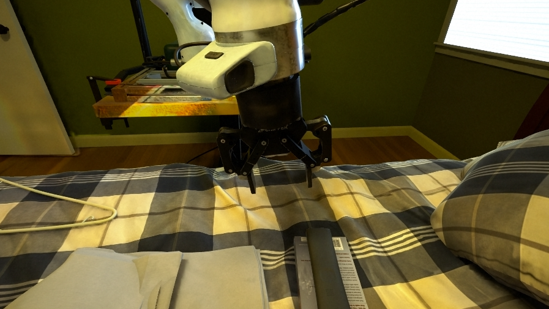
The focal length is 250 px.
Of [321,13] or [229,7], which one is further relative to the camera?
[321,13]

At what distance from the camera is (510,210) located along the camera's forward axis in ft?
1.353

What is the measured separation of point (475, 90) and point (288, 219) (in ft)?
6.122

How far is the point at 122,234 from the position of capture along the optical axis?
526mm

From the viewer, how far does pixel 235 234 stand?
540mm

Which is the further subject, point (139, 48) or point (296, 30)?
point (139, 48)

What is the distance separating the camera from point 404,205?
2.052ft

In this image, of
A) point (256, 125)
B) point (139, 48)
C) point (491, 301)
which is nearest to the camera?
point (256, 125)

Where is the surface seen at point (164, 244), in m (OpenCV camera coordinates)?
(-0.223, 0.183, 0.503)

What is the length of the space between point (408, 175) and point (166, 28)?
70.84 inches

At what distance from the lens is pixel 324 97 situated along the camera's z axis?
2.146 metres

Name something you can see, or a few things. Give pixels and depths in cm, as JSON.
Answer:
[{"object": "folded cloth", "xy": [152, 280], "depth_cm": 40.5}, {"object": "dark elongated box", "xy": [328, 281], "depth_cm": 40.4}]

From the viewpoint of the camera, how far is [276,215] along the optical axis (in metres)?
0.596

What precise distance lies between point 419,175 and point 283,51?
0.713 m

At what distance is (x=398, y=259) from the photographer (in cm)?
50.8

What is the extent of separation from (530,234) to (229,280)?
19.05 inches

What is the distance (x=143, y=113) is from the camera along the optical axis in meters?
0.719

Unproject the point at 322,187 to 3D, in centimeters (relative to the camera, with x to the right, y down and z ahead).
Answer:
(12.9, 8.8, 66.2)
